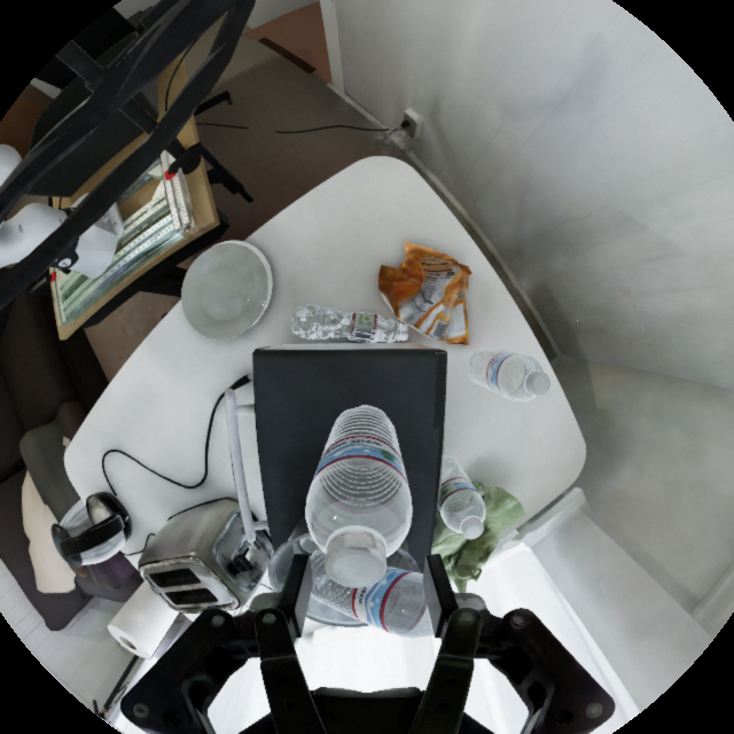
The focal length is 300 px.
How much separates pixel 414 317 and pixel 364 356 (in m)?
0.147

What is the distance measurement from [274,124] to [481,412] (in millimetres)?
1566

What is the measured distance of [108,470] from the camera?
0.537m

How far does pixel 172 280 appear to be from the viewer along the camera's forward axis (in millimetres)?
718

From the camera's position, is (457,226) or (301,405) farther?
(457,226)

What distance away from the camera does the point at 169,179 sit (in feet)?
1.523

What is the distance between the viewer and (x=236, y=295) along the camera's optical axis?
48.5 cm

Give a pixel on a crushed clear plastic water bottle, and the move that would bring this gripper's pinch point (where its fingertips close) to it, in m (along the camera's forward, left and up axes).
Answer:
(322,318), offset (0.319, 0.066, 0.169)

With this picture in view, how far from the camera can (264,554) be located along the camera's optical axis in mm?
496

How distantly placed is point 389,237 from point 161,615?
0.895m

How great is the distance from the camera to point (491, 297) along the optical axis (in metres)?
0.492

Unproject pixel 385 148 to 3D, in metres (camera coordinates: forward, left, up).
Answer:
(1.143, -0.087, 1.001)

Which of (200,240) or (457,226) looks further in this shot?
(200,240)

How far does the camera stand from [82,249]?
1.246ft

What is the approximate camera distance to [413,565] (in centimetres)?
24.2

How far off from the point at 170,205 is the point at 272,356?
18.91 inches

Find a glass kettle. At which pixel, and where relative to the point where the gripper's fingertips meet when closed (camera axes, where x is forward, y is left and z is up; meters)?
(84, 546), offset (0.227, 0.588, -0.277)

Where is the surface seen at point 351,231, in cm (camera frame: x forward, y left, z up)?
(48.0, 2.6, 23.0)

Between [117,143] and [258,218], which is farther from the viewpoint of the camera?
[258,218]

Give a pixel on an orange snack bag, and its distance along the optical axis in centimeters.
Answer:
(418, 286), 42.9 centimeters
